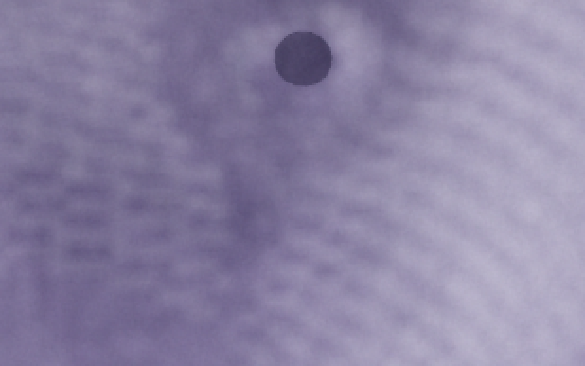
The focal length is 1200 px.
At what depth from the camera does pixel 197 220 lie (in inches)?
7.35

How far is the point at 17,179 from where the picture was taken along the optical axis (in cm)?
18.4

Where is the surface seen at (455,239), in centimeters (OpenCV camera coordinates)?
(2.5, 0.9, 18.8)

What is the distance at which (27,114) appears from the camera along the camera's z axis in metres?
0.18

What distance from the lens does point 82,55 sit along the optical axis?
0.17 m

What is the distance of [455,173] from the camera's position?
181 mm

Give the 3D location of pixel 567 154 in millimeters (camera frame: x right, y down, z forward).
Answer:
(41, -4, 180)

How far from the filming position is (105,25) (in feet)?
0.56

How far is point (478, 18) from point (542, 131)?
2.1cm

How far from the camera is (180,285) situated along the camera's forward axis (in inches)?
7.62

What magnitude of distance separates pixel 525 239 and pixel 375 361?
0.109 feet

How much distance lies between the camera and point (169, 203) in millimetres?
185

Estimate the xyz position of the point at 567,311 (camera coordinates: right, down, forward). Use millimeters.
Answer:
(45, 21, 195)

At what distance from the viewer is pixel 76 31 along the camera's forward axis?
171 mm
